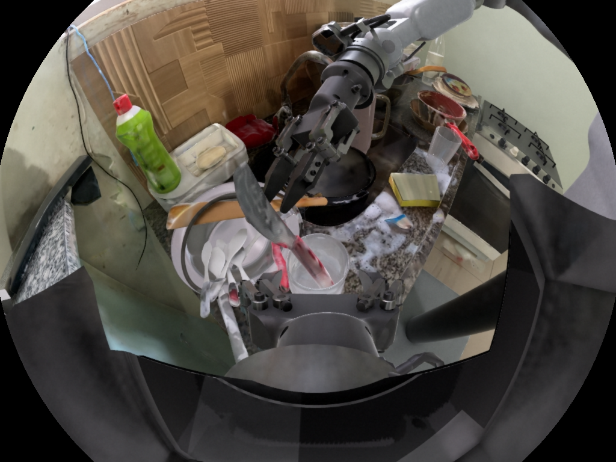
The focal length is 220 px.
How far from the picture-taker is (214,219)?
1.123ft

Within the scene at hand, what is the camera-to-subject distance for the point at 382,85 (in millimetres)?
253

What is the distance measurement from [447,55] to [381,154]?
1.076 meters

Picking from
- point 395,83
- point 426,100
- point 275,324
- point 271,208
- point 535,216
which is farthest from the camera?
point 395,83

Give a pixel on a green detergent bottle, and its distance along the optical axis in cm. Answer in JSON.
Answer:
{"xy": [157, 159], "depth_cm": 30.4}

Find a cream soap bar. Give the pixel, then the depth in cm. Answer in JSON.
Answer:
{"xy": [207, 163], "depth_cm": 39.1}

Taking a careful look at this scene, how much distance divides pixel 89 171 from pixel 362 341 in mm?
445

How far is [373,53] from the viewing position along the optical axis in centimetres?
20.5

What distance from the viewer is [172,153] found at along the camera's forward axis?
0.398m

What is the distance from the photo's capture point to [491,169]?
0.726 meters

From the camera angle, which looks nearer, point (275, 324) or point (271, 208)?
point (275, 324)

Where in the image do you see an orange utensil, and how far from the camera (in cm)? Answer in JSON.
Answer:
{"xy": [229, 208], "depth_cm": 35.3}

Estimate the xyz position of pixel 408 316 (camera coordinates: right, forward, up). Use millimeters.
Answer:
(448, 844, -379)

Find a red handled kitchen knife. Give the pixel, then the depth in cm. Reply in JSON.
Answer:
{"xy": [245, 182], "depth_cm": 18.3}

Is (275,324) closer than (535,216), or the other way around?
(535,216)

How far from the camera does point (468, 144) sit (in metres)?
0.414

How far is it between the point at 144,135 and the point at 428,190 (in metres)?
0.529

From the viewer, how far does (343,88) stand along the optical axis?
8.20 inches

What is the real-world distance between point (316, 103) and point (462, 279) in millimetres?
1474

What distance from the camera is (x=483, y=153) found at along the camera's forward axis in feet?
2.315

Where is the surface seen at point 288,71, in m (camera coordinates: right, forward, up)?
(-0.046, 0.412, 0.372)
